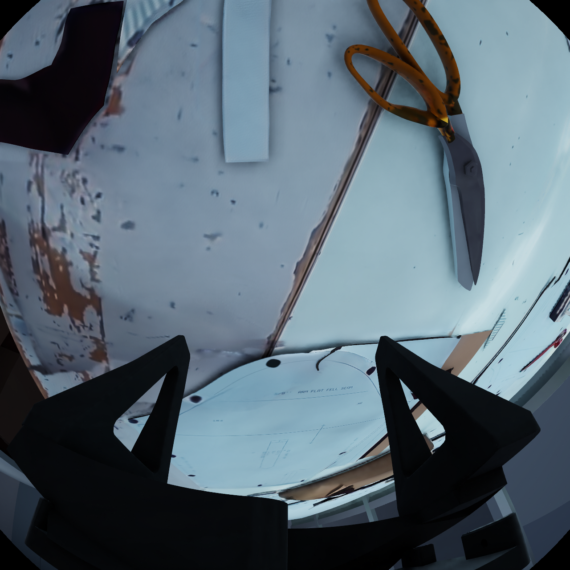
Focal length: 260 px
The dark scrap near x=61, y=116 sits nine centimetres from the camera.
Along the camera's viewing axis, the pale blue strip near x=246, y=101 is twelve centimetres out.
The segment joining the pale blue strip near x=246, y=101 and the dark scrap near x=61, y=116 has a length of twelve centimetres.
